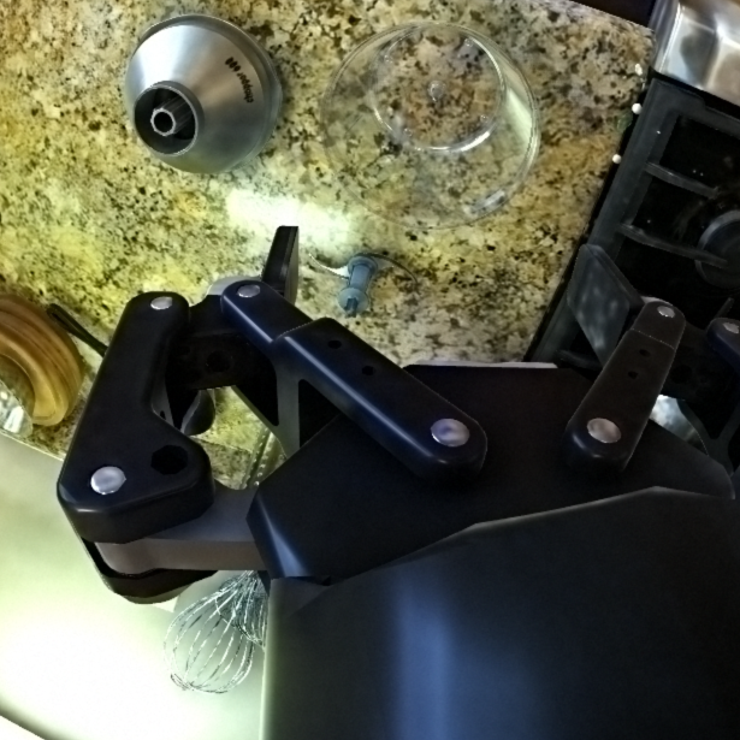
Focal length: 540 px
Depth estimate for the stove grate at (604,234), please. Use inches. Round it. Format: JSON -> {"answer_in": 16}
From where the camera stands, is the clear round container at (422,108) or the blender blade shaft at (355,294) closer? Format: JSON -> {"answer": "clear round container"}
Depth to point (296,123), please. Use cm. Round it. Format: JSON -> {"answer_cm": 41}
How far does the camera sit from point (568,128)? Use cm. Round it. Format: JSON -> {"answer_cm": 37}
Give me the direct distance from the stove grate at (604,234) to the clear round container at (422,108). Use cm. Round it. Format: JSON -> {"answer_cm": 18}
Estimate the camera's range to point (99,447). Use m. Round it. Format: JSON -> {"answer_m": 0.08}
